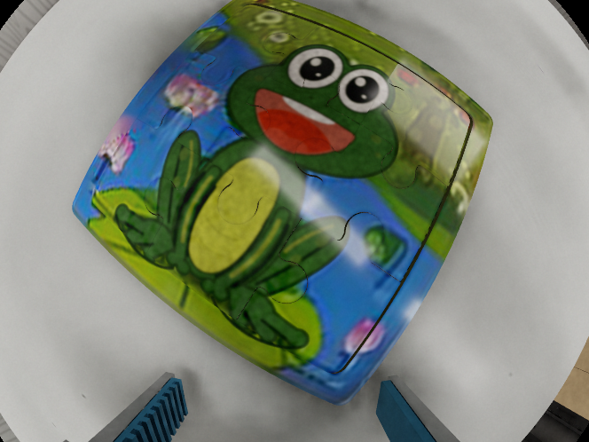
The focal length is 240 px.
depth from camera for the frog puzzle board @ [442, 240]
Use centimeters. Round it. Approximately 8 centimeters
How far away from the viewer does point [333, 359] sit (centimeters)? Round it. Approximately 8 centimeters
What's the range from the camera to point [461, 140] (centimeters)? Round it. Approximately 8 centimeters
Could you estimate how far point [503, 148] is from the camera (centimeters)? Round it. Approximately 9 centimeters
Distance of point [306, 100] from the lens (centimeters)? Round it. Approximately 8 centimeters
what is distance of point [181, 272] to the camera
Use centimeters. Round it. Approximately 8 centimeters
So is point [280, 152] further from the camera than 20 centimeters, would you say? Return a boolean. False
